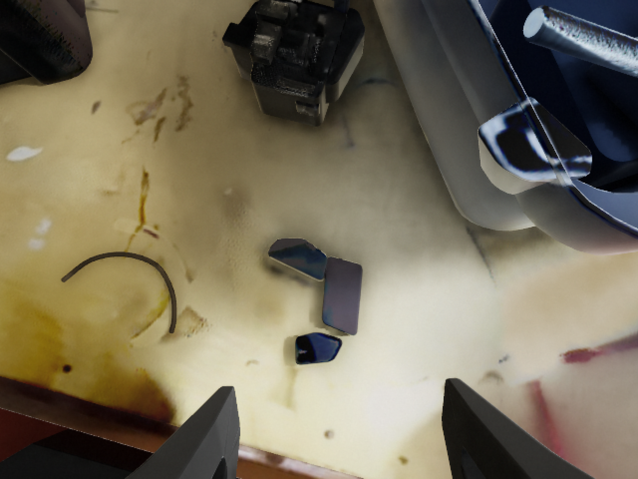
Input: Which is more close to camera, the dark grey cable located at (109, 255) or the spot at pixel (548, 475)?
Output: the spot at pixel (548, 475)
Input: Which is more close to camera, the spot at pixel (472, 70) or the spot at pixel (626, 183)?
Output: the spot at pixel (472, 70)
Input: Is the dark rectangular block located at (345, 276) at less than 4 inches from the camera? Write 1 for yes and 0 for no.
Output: 0
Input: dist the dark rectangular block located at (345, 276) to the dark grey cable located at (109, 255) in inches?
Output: 4.8 inches
